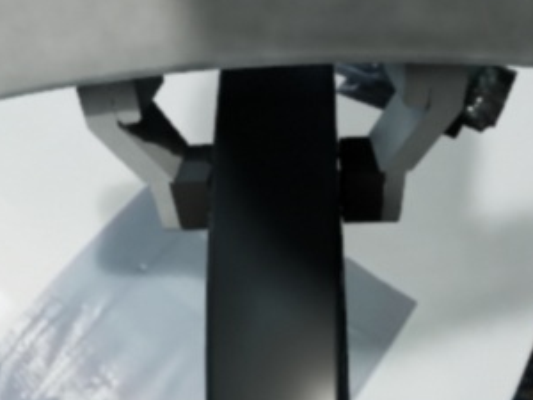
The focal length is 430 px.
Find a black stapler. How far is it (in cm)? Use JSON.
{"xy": [297, 384], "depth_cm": 7.5}
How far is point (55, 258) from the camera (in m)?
0.248
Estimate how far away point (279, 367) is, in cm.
7.7
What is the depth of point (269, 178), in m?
0.095
